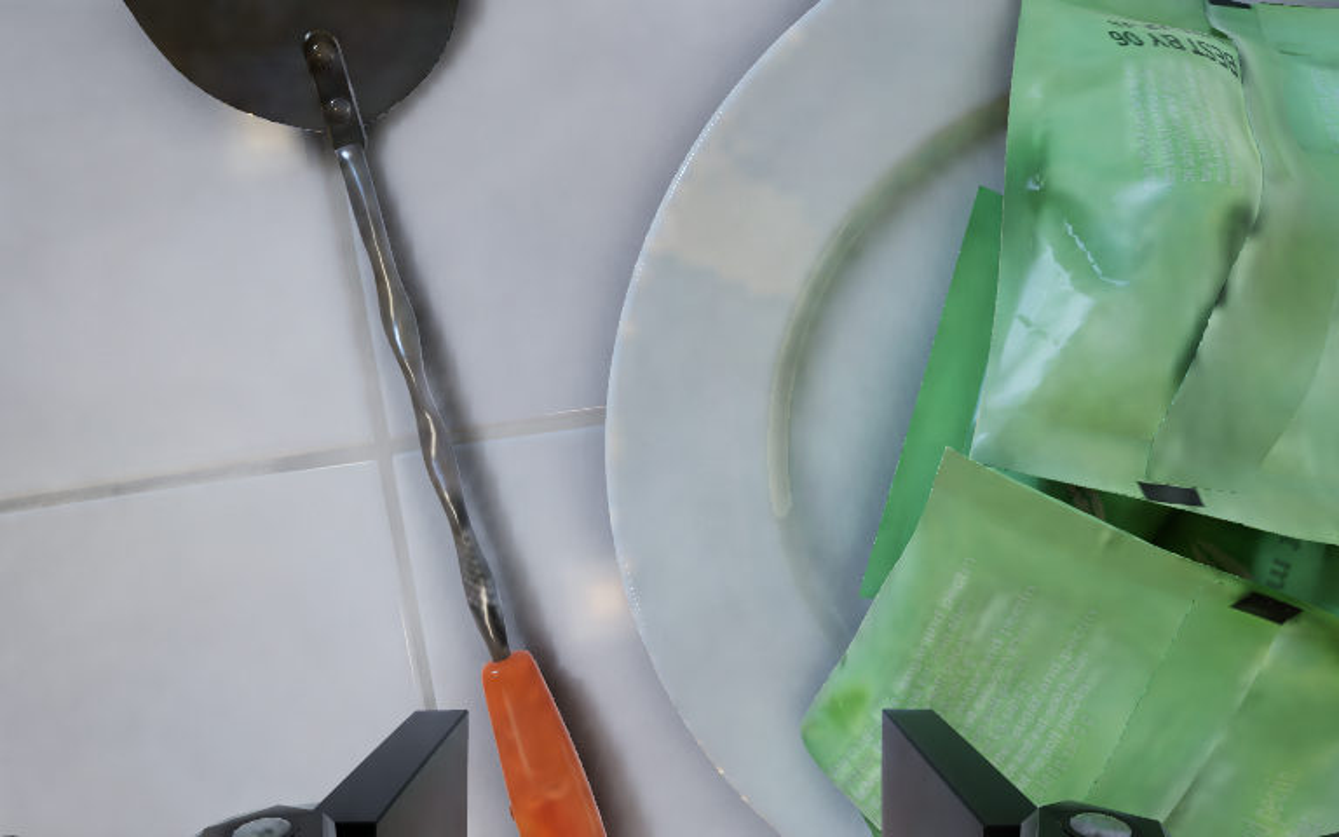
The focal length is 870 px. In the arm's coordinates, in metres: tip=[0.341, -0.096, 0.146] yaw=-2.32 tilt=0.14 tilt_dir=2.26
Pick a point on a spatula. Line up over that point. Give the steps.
Spatula: pixel (386, 53)
Spot straight below the gripper: (680, 637)
Gap right in the picture: about -0.062 m
Gap up in the picture: about 0.118 m
Picture right, in the arm's axes = (cos(yaw), sin(yaw)) = (cos(-2.32), sin(-2.32)) = (-0.681, -0.732)
Picture up, in the arm's axes = (-sin(yaw), cos(yaw)) = (0.732, -0.681)
Move = gap right * picture right + gap up * picture up = -0.062 * (-0.681, -0.732) + 0.118 * (0.732, -0.681) = (0.129, -0.035) m
Goal = tip + move = (0.341, -0.096) + (0.129, -0.035) = (0.470, -0.131) m
Length of the move = sqrt(0.129^2 + (-0.035)^2) = 0.134 m
Lined up to begin with (within 0.02 m)? 0.134 >= 0.02, so no
